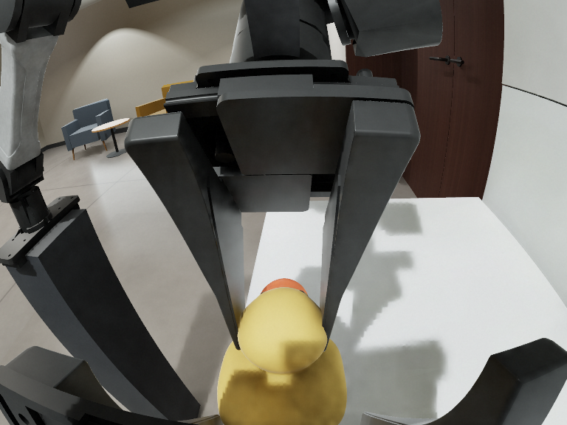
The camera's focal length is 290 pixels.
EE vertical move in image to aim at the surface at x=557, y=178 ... up
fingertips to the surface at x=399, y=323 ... 18 cm
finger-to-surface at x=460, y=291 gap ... 26 cm
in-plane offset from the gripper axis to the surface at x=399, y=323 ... right 11 cm, then down 2 cm
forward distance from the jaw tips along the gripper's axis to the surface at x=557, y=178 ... 16 cm
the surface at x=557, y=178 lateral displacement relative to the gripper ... right 35 cm
